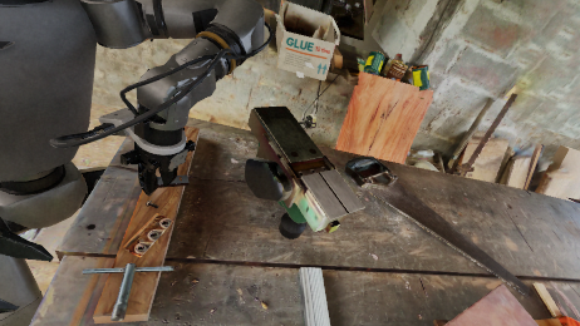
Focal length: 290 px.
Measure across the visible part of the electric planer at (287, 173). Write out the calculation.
Physical span ≈ 14.3 cm
Edge pixels: (256, 196), (320, 151)
Span in pixels = √((320 − 256)² + (196 − 151)²) = 78 px
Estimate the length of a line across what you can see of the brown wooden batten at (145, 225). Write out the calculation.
Physical span ≈ 6.5 cm
Edge pixels: (130, 221), (171, 233)
Span in pixels = √((171 − 130)² + (233 − 221)²) = 43 px
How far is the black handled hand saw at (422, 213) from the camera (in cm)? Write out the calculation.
Physical span ≈ 54.7 cm
Edge pixels: (350, 159), (528, 292)
Span in pixels = √((528 − 350)² + (292 − 159)²) = 222 px
Depth = focal length × physical span / span in pixels = 290 × 54.7 / 222 = 71.5 cm
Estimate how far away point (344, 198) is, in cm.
48.1
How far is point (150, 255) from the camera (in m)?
0.441
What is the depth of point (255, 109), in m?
0.563
